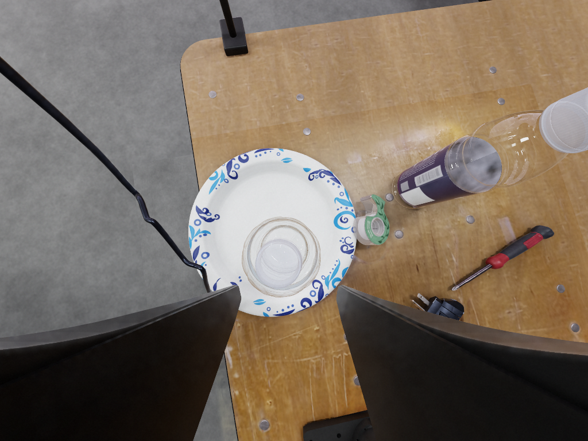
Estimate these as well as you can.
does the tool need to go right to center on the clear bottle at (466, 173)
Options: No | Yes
Yes
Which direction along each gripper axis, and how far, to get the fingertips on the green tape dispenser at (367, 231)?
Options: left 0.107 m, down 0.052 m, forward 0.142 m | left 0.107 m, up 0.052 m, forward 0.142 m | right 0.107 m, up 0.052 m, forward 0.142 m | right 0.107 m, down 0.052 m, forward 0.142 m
right 0.107 m, down 0.052 m, forward 0.142 m
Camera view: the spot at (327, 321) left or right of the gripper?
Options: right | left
right
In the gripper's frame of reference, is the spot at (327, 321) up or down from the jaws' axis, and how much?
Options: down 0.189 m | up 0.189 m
down 0.189 m
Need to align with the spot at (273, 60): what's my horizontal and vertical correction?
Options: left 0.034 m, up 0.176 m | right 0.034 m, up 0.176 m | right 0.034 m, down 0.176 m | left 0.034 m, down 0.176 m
left 0.034 m, up 0.176 m
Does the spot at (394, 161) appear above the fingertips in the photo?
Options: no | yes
yes
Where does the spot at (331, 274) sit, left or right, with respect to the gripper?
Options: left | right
right
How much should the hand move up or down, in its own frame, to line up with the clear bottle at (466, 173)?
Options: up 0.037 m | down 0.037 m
up 0.037 m
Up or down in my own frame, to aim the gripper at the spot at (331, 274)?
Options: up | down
down
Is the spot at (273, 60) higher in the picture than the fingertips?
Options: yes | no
yes
